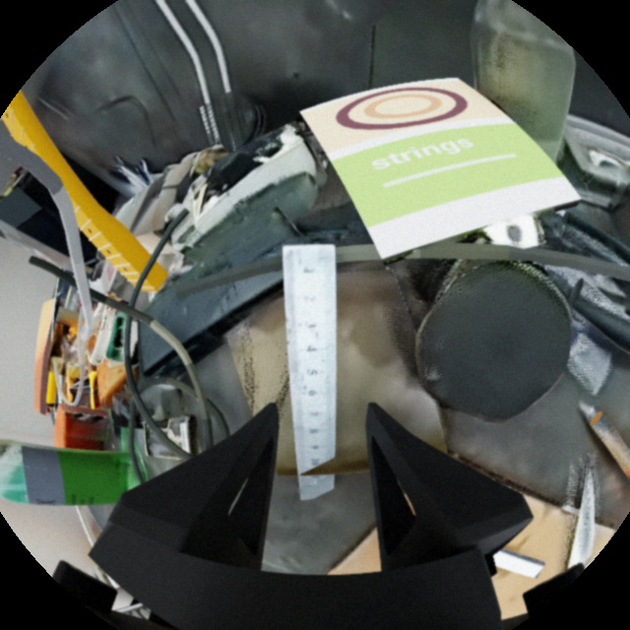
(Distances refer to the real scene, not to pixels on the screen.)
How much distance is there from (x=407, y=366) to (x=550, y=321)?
6.8 centimetres

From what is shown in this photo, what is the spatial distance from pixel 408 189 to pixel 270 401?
4.92 inches

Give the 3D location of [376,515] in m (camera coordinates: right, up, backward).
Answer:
(0.023, -0.076, -0.074)

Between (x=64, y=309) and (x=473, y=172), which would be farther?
(x=64, y=309)

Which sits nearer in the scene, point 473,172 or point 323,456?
point 473,172

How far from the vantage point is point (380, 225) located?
9.0cm

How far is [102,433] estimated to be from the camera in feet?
0.717

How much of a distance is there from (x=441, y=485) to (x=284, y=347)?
11.2cm

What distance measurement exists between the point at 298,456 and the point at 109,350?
21.2cm

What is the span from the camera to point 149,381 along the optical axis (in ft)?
0.552

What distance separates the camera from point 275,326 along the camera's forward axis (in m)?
0.150

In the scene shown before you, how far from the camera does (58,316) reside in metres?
0.301

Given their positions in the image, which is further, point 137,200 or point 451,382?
point 137,200

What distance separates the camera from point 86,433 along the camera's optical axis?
197 mm

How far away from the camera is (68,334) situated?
0.980ft

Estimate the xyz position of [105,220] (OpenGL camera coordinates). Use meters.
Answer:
(-0.190, 0.085, -0.167)

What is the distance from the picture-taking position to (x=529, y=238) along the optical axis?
0.232 feet
